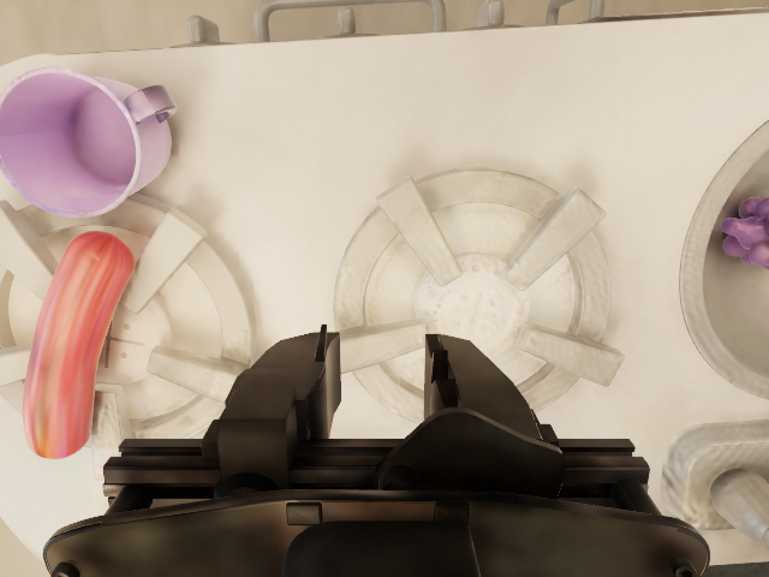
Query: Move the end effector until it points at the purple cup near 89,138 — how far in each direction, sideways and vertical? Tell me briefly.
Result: Translate 12.6 cm left and 5.4 cm up.
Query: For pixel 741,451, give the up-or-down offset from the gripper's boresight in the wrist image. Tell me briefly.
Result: 10.0 cm down in the wrist view.
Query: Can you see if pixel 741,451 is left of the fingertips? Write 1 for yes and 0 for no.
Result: 0
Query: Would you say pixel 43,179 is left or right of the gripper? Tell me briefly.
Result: Left, I think.
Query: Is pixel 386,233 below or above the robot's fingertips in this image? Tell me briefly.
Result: In the image, pixel 386,233 is above the robot's fingertips.
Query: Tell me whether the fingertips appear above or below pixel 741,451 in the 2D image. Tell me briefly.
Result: In the 2D image, the fingertips are above pixel 741,451.
